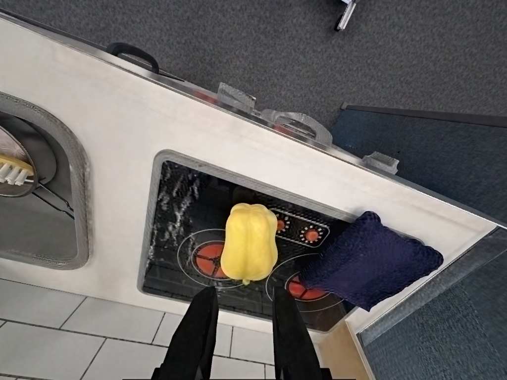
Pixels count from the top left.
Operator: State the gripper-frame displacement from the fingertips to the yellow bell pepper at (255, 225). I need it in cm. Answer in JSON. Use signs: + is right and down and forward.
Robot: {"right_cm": 1, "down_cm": -3, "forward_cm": 3}
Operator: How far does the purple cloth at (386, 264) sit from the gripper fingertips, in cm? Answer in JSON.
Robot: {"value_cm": 14}
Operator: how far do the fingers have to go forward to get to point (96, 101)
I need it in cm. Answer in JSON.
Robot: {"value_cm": 7}
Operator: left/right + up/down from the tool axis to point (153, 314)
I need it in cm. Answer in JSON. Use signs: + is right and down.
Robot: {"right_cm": -13, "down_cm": 15}
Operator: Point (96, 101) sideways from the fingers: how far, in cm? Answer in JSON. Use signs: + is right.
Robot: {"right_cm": -11}
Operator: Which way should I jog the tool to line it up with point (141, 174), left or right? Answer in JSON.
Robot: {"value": "left"}
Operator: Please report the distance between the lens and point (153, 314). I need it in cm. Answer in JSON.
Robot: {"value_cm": 24}
